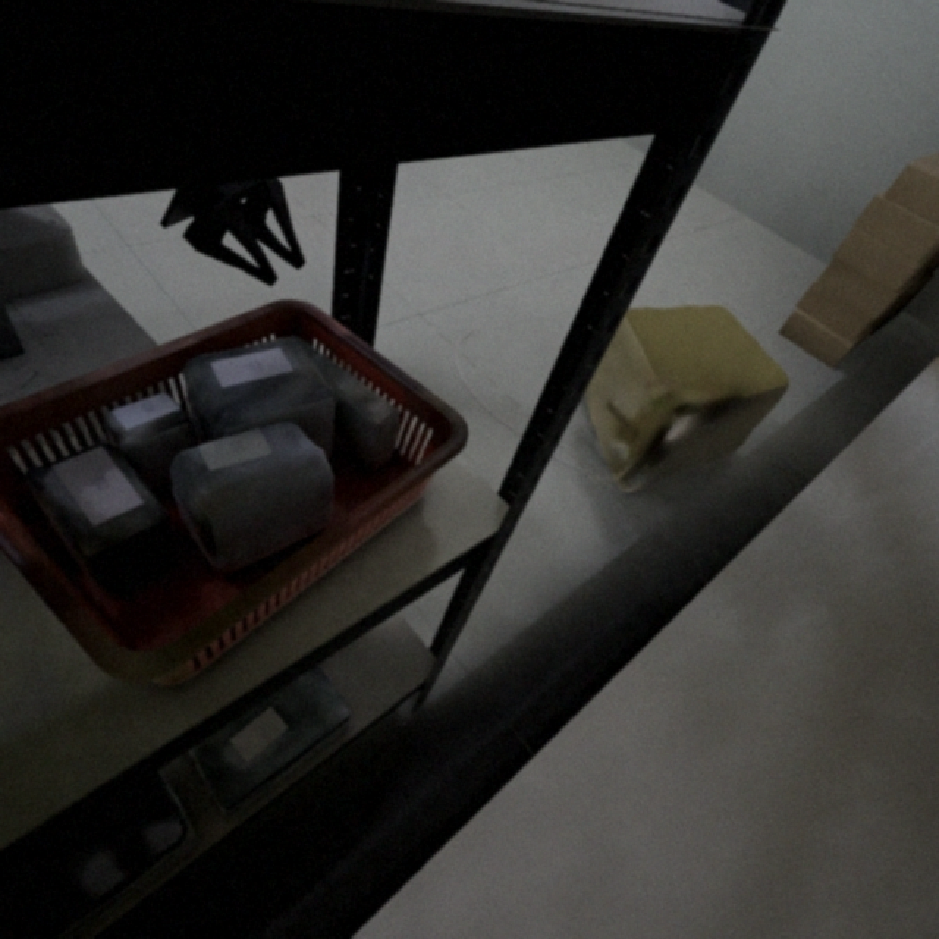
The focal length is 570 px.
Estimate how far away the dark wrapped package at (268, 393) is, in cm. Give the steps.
Actual span ≈ 12.8 cm
Edge pixels: (185, 383), (335, 402)
Span in the image = √((335 − 185)² + (402 − 383)²) = 151 px
Distance = focal length × actual span / span in the image = 570 × 12.8 / 151 = 48.3 cm
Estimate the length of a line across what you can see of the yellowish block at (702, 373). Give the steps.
Actual span ≈ 46.2 cm
Edge pixels: (591, 415), (764, 350)
Span in the image = √((764 − 591)² + (415 − 350)²) = 185 px
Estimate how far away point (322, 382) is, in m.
0.51
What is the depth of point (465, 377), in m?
1.61
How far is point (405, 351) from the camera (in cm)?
162.1
